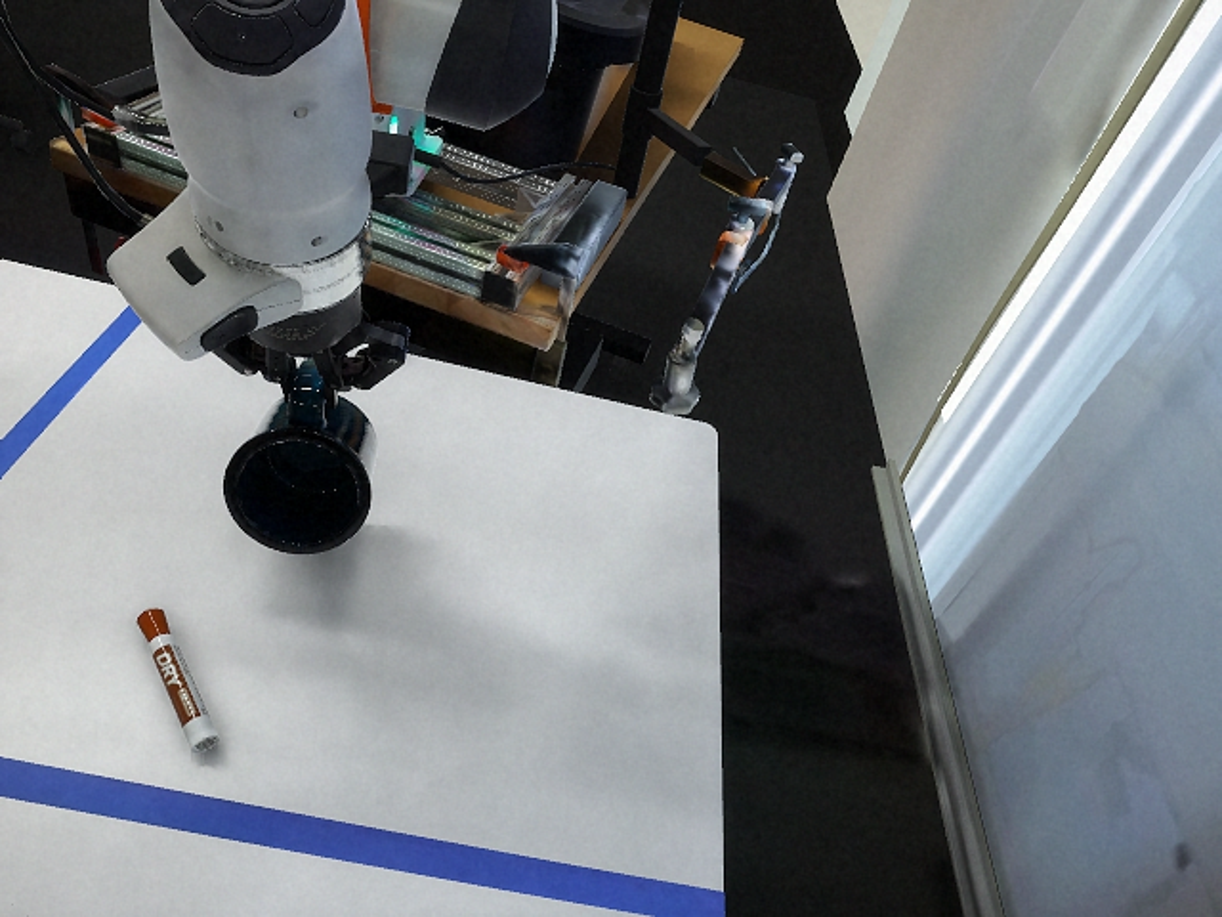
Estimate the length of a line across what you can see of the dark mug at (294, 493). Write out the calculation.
Real size ≈ 12.9 cm
Edges: (259, 542), (358, 407)
Size in the image = sqrt((358 - 259)^2 + (542 - 407)^2) = 167 px
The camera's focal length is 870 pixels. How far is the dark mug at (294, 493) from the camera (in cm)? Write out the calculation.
Distance from the camera = focal length * real size / size in the image = 870 * 12.9 / 167 = 67.2 cm
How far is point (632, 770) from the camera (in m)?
0.645
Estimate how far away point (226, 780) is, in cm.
57.5
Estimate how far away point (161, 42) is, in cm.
33.2
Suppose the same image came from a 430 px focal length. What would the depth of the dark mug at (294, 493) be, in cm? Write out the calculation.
Distance from the camera = focal length * real size / size in the image = 430 * 12.9 / 167 = 33.2 cm
